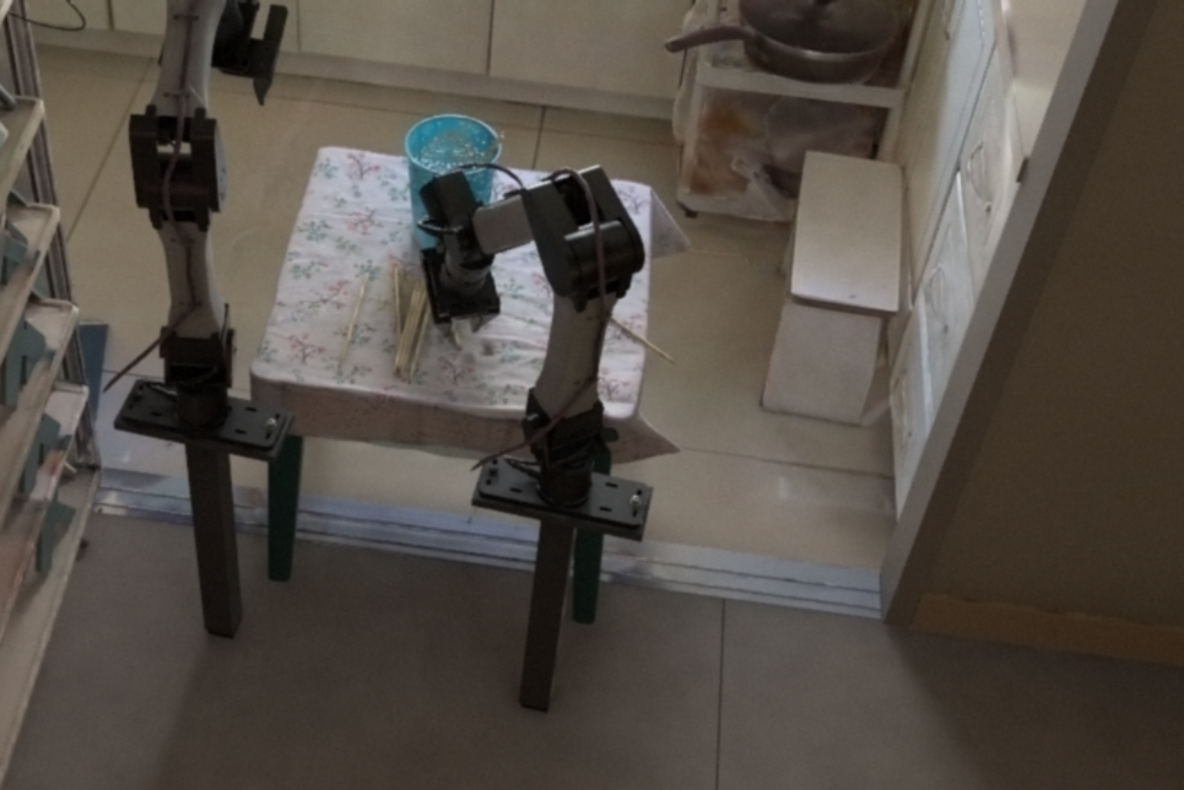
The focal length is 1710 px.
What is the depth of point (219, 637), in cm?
244.9
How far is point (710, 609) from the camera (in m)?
2.524
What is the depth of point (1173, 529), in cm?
230.2
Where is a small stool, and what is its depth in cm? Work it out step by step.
Location: (851, 213)
Edges: (817, 416), (861, 158)
Span in pixels = √((861 − 817)² + (416 − 158)²) = 262 px
True span ≈ 43.9 cm
Distance = focal length × true span ÷ span in pixels = 1710 × 43.9 ÷ 262 = 286.5 cm
